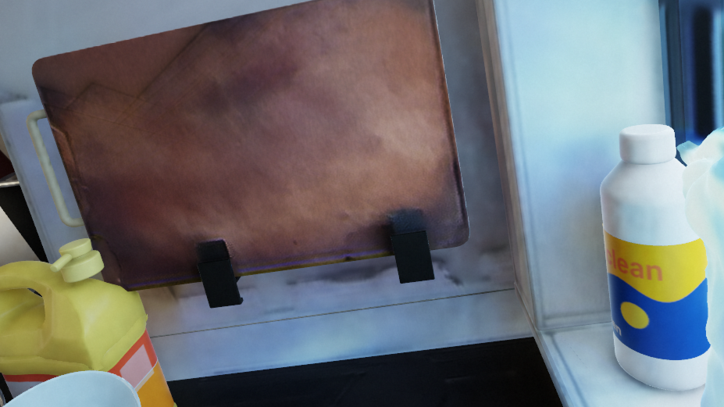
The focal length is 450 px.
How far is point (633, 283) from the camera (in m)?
0.33
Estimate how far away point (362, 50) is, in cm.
39.7
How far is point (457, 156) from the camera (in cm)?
41.2
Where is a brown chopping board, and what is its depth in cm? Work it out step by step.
Pixel: (283, 154)
Edges: (223, 18), (263, 273)
Size in pixels = √((263 − 223)² + (273 − 18)²) = 258 px
Real size ≈ 24.7 cm
Depth = focal length × real size / size in pixels = 450 × 24.7 / 258 = 43.1 cm
